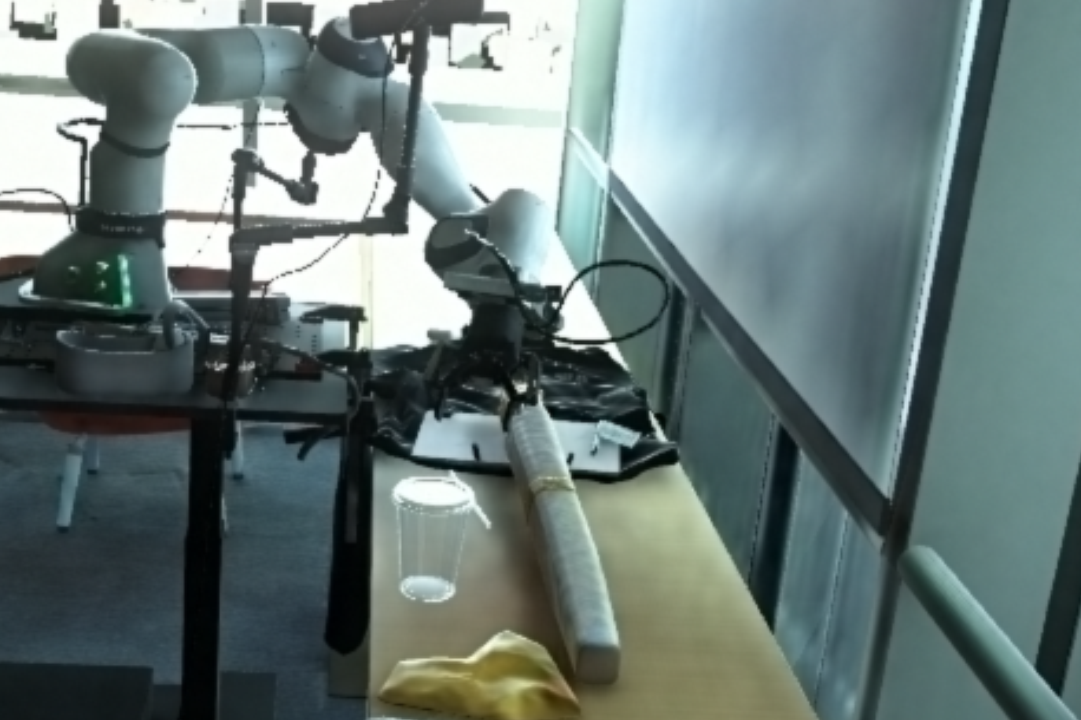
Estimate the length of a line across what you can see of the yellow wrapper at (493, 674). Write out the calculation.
True span ≈ 16.9 cm
Edge pixels: (407, 661), (568, 687)
Span in the image = √((568 - 407)² + (687 - 661)²) = 163 px
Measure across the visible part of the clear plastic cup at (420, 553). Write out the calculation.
True span ≈ 6.9 cm
Edge pixels: (399, 552), (459, 556)
Span in the image = √((459 - 399)² + (556 - 552)²) = 60 px
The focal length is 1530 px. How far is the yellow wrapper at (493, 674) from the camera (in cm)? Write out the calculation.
Depth = focal length · true span / span in the image = 1530 · 16.9 / 163 = 158.6 cm
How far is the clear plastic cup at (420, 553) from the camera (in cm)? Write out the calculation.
Depth = focal length · true span / span in the image = 1530 · 6.9 / 60 = 175.9 cm
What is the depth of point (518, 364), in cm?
200.3
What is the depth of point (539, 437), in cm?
212.4
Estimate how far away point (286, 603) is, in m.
3.33
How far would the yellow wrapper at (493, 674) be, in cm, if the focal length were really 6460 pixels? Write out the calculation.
Depth = focal length · true span / span in the image = 6460 · 16.9 / 163 = 669.8 cm
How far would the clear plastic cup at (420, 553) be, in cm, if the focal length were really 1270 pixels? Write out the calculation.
Depth = focal length · true span / span in the image = 1270 · 6.9 / 60 = 146.1 cm
